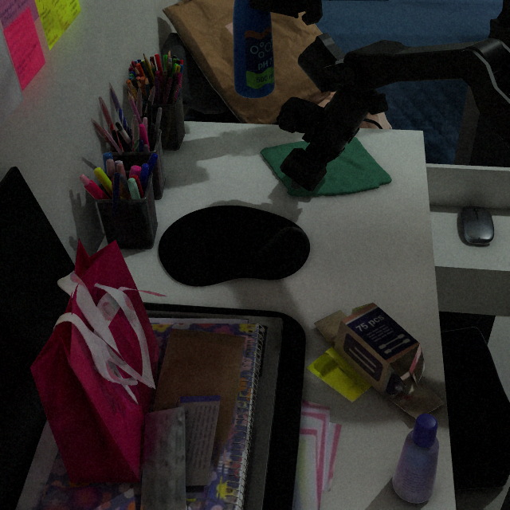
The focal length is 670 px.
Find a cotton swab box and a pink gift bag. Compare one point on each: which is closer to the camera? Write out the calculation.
Cotton swab box: at (370, 352), depth ~ 79.5 cm
Pink gift bag: at (103, 316), depth ~ 66.1 cm
Depths: 66.1 < 79.5
Closer: pink gift bag
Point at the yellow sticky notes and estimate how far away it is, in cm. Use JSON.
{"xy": [347, 376], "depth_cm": 82.6}
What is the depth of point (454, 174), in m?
1.28
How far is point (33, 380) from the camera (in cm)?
73.8
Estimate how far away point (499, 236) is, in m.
1.25
